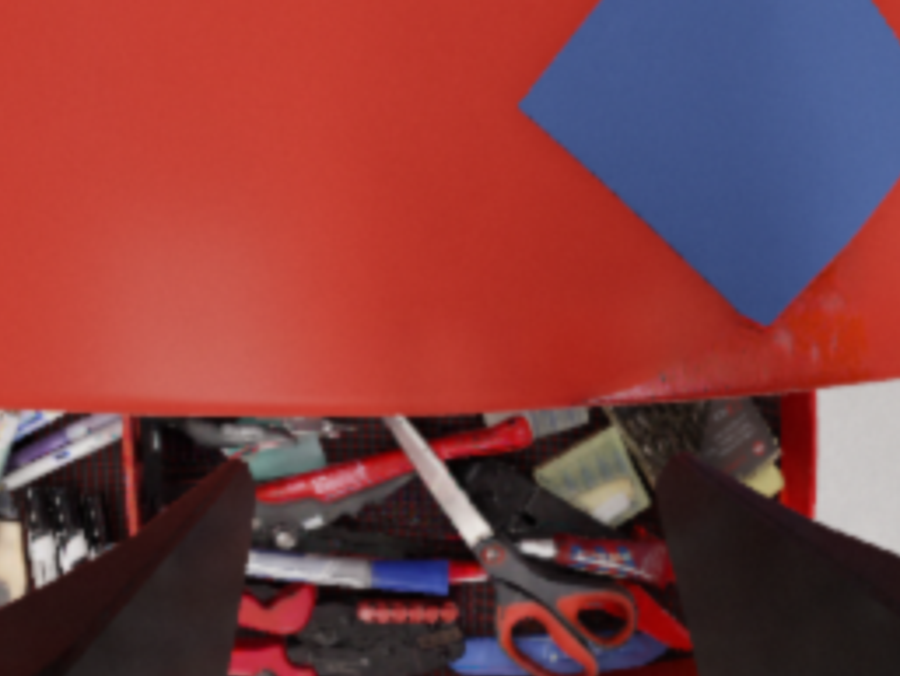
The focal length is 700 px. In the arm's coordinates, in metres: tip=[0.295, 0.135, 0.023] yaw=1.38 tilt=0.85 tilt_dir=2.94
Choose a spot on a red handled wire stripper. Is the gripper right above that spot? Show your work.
Red handled wire stripper: pixel (292, 502)
Spot straight below the gripper: (433, 413)
Offset right in the picture ≈ -0.063 m
Offset up in the picture ≈ -0.064 m
Picture right, in the arm's axes = (cos(yaw), sin(yaw)) = (cos(1.38), sin(1.38)) = (0.190, 0.982)
Picture up, in the arm's axes = (-sin(yaw), cos(yaw)) = (-0.982, 0.190)
Move = offset right × picture right + offset up × picture up = -0.063 × (0.190, 0.982) + (-0.064) × (-0.982, 0.190) = (0.051, -0.074) m
New position = tip + move = (0.295, 0.135) + (0.051, -0.074) = (0.346, 0.061) m
Distance to move = √(0.051² + (-0.074)²) = 0.090 m
Lined up (within 0.02 m)? 0.090 ≥ 0.02, so no
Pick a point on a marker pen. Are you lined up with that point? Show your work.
Marker pen: pixel (421, 576)
Spot straight below the gripper: (433, 413)
Offset right in the picture ≈ 0.002 m
Offset up in the picture ≈ -0.097 m
Picture right, in the arm's axes = (cos(yaw), sin(yaw)) = (cos(1.38), sin(1.38)) = (0.190, 0.982)
Picture up, in the arm's axes = (-sin(yaw), cos(yaw)) = (-0.982, 0.190)
Move = offset right × picture right + offset up × picture up = 0.002 × (0.190, 0.982) + (-0.097) × (-0.982, 0.190) = (0.096, -0.016) m
New position = tip + move = (0.295, 0.135) + (0.096, -0.016) = (0.391, 0.119) m
Distance to move = √(0.096² + (-0.016)²) = 0.097 m
Lined up (within 0.02 m)? 0.097 ≥ 0.02, so no
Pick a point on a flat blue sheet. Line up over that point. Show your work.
Flat blue sheet: pixel (688, 85)
Spot straight below the gripper: (433, 413)
Offset right in the picture ≈ 0.084 m
Offset up in the picture ≈ 0.104 m
Picture right, in the arm's axes = (cos(yaw), sin(yaw)) = (cos(1.38), sin(1.38)) = (0.190, 0.982)
Picture up, in the arm's axes = (-sin(yaw), cos(yaw)) = (-0.982, 0.190)
Move = offset right × picture right + offset up × picture up = 0.084 × (0.190, 0.982) + 0.104 × (-0.982, 0.190) = (-0.086, 0.102) m
New position = tip + move = (0.295, 0.135) + (-0.086, 0.102) = (0.209, 0.237) m
Distance to move = √((-0.086)² + 0.102²) = 0.133 m
Lined up already (within 0.02 m)? 0.133 ≥ 0.02, so no
